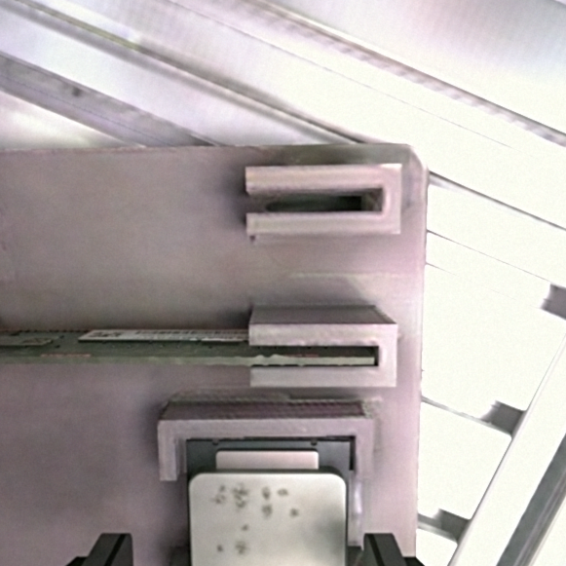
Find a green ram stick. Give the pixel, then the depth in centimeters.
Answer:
(149, 345), 10.7 centimeters

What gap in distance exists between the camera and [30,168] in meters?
0.120

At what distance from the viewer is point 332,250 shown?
123mm

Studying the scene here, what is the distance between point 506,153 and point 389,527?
118 mm

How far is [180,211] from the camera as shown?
4.79 inches

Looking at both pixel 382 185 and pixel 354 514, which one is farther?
pixel 354 514

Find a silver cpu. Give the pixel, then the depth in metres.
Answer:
[298, 504], 0.115 metres

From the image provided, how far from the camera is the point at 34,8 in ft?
0.403

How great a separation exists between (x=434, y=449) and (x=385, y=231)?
80 mm

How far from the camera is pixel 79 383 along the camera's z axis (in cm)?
12.7

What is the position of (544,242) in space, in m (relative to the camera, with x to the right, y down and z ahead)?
(0.077, -0.012, 0.131)

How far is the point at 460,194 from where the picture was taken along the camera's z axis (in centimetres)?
13.0

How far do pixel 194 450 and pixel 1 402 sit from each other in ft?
0.203

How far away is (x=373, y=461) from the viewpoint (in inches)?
5.16

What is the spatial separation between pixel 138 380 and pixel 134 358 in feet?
0.115

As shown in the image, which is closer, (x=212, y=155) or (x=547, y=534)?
(x=212, y=155)

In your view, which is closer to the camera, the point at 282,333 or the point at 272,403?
the point at 282,333

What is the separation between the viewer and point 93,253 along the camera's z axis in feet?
0.403

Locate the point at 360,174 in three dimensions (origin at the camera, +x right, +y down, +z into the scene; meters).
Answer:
(0.017, -0.024, 0.097)
